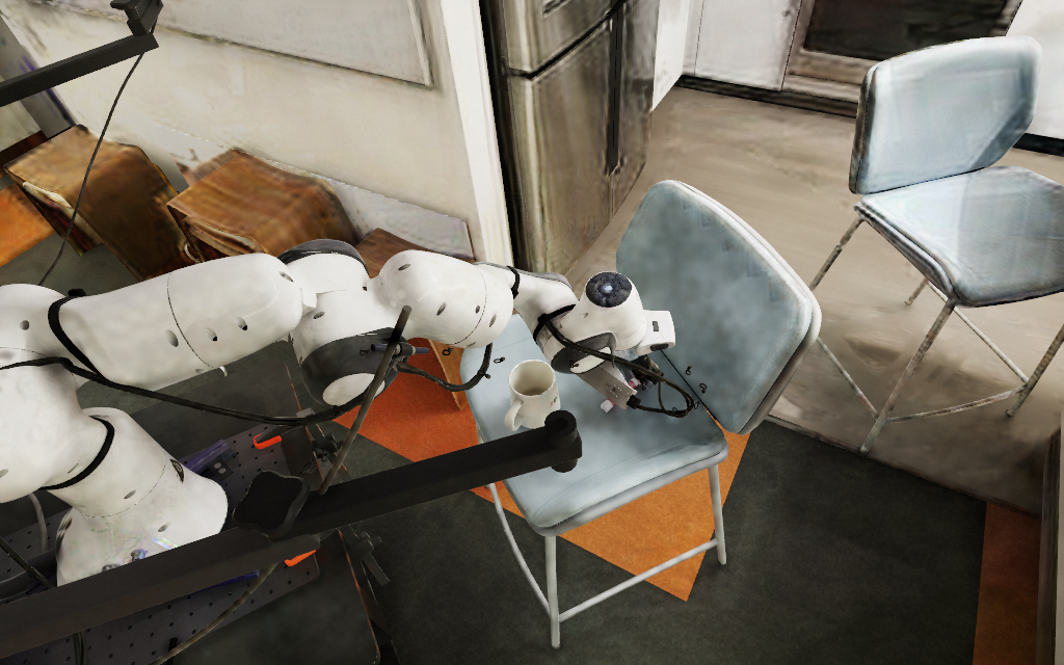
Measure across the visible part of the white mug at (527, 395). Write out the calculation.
Real size ≈ 9.4 cm
Endpoints: (509, 395), (558, 395)
Apparent size = 558 - 509 = 49 px
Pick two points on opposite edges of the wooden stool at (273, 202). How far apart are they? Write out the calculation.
Real size ≈ 55.2 cm
Endpoints: (171, 215), (337, 195)
Apparent size = √((337 - 171)² + (215 - 195)²) = 167 px
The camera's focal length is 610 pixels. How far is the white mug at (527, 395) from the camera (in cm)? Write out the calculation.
Distance from the camera = focal length · real size / apparent size = 610 · 9.4 / 49 = 117.0 cm
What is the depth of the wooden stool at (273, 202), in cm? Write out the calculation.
Distance from the camera = focal length · real size / apparent size = 610 · 55.2 / 167 = 201.6 cm
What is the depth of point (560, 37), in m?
1.612
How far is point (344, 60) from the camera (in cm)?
155.0
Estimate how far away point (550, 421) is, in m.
0.338
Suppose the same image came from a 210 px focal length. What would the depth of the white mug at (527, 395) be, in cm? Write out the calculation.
Distance from the camera = focal length · real size / apparent size = 210 · 9.4 / 49 = 40.3 cm
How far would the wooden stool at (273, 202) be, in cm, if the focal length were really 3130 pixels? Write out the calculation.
Distance from the camera = focal length · real size / apparent size = 3130 · 55.2 / 167 = 1034.6 cm
